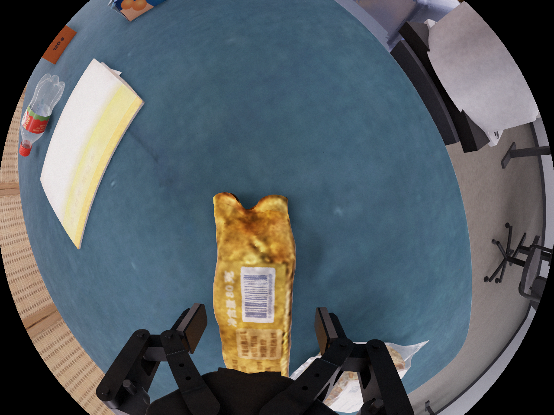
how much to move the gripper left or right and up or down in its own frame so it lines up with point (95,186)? left by 18.4 centimetres, up by 10.4 centimetres
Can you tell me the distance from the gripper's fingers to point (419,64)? 30.8 centimetres
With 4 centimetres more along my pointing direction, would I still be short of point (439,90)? no
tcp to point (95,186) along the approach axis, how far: 1.8 centimetres
